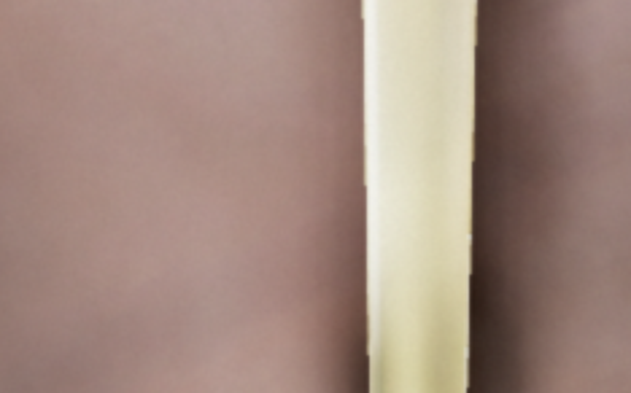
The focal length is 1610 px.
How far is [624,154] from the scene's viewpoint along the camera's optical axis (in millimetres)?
108

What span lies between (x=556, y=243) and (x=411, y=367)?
13 millimetres

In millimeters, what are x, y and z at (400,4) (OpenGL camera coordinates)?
(5, 12, -98)

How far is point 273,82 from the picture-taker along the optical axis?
0.11 m

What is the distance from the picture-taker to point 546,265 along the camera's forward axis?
11.3 cm

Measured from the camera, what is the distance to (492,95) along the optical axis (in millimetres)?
106

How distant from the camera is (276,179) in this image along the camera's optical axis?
0.361ft

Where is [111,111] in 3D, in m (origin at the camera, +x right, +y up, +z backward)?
(-0.013, 0.006, -0.108)

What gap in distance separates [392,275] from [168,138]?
0.02 m

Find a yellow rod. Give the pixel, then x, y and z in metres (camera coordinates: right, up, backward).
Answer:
(416, 289), at (0.007, -0.006, -0.108)

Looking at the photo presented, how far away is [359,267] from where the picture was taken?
0.372ft

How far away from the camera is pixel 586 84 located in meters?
0.10

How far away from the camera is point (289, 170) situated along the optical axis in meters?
0.11
